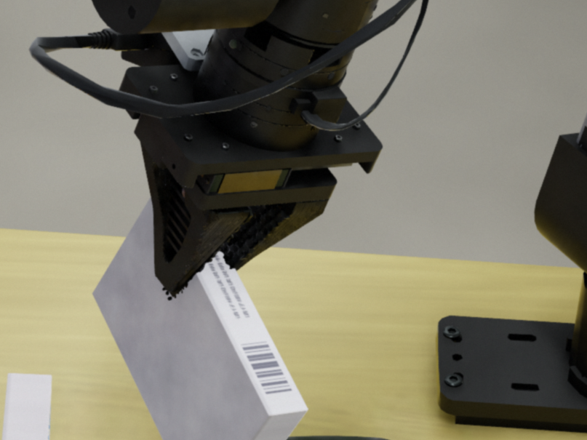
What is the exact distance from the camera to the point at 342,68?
1.08 meters

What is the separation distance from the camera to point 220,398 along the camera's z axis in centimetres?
112.8

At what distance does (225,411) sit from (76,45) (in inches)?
6.81

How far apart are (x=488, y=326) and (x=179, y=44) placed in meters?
0.34

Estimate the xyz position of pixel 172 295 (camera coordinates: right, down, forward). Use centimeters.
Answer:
(-5.4, 3.4, 115.3)

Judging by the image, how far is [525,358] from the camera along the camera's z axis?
1368 millimetres

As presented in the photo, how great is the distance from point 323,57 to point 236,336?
176mm

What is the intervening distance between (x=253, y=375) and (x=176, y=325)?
5.8 centimetres

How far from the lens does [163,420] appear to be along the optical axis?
3.827ft

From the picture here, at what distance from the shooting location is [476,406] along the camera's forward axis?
1.34m

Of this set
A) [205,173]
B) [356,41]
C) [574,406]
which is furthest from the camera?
[574,406]

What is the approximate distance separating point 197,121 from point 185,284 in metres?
0.09

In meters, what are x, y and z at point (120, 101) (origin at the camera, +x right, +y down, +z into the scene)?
(-0.069, -0.048, 1.034)

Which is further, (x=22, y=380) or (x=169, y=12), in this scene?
(x=22, y=380)

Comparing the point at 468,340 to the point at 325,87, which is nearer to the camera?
the point at 325,87

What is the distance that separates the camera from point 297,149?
1.09 metres

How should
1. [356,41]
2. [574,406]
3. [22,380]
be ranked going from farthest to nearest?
[574,406] → [22,380] → [356,41]

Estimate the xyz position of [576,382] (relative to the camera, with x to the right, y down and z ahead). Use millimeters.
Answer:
(147, 84, 1348)

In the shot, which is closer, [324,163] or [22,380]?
[324,163]

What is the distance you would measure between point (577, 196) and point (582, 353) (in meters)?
0.11

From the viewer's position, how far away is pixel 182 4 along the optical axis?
0.99m

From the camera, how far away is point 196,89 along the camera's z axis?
1.09 metres

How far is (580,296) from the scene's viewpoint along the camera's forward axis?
4.390ft
